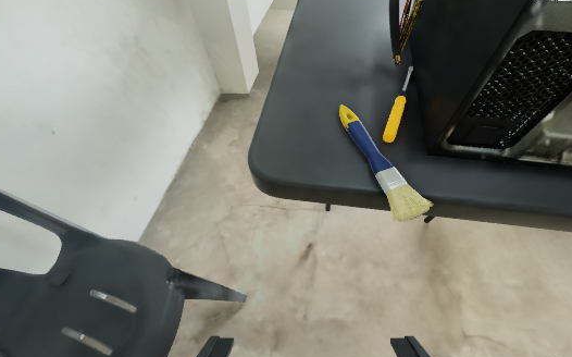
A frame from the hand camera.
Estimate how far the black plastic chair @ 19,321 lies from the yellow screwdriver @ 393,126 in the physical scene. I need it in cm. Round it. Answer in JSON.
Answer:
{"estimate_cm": 85}
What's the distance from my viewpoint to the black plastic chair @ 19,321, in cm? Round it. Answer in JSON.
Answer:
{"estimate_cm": 56}
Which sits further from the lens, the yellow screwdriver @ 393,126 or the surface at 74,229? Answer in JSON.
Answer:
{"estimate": "surface at 74,229"}
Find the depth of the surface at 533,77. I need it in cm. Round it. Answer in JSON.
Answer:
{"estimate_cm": 22}
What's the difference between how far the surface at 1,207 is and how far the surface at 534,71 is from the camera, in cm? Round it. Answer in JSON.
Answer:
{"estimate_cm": 31}
